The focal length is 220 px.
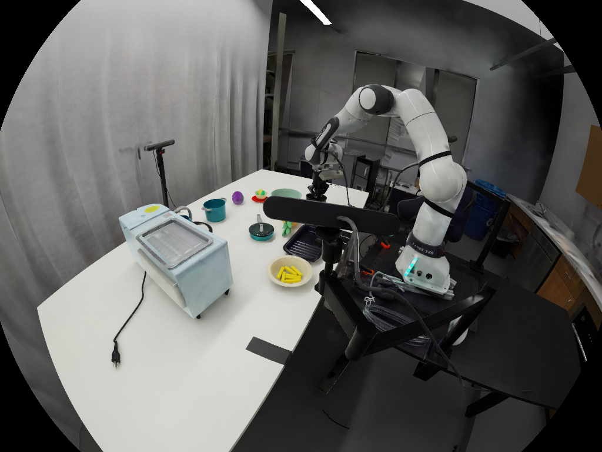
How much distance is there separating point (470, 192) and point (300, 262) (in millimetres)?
1440

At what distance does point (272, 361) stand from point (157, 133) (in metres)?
1.239

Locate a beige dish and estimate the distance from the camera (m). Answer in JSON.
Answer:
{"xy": [276, 266], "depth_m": 0.771}

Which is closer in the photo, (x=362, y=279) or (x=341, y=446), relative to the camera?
(x=362, y=279)

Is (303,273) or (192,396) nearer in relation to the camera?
(192,396)

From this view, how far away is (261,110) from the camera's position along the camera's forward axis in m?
2.128

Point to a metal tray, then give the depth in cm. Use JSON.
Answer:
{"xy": [174, 248], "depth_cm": 52.7}

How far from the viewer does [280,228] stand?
40.46 inches

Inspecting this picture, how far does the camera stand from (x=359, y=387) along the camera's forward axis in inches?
40.31

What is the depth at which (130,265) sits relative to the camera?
69.1 cm

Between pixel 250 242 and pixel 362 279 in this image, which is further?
pixel 250 242

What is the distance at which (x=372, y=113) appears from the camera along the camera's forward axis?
1.934 ft

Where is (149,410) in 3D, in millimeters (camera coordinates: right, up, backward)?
(-360, -436, -289)

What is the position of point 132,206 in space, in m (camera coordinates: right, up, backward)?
(-0.946, 0.111, -0.964)

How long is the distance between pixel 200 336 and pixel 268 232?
51.8 centimetres

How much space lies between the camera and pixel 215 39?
101.9 cm

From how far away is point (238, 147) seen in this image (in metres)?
1.738

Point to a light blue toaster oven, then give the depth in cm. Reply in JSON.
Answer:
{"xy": [208, 271], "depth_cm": 53.7}

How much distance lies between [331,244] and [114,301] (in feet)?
2.551

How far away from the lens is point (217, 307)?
23.90 inches
